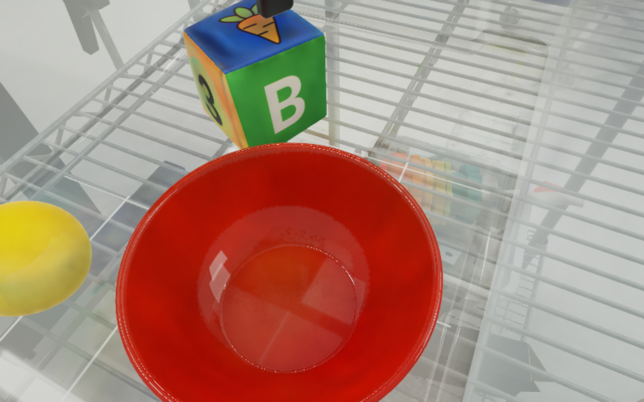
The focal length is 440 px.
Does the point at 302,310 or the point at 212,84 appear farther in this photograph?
the point at 212,84

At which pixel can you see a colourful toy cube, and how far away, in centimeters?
(284,63), 29.6 centimeters

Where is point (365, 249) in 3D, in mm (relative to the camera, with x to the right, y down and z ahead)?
(26, 29, 269)

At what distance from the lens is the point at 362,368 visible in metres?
0.22

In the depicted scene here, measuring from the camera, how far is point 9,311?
236 mm

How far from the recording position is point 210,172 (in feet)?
0.84

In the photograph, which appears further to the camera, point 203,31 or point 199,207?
point 203,31

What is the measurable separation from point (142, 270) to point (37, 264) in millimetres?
57

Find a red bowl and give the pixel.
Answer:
(250,268)

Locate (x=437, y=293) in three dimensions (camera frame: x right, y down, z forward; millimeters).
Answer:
(53, 43, 205)

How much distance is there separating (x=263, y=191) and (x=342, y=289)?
0.08 meters

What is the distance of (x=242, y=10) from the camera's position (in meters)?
0.32

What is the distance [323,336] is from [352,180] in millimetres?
91

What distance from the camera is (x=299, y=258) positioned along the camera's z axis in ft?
0.92

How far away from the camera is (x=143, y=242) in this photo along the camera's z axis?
0.757 ft

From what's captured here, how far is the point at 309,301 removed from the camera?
262 millimetres

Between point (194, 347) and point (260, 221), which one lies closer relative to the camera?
point (194, 347)

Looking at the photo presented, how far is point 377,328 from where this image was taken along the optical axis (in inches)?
9.46

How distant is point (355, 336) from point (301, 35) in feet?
0.65
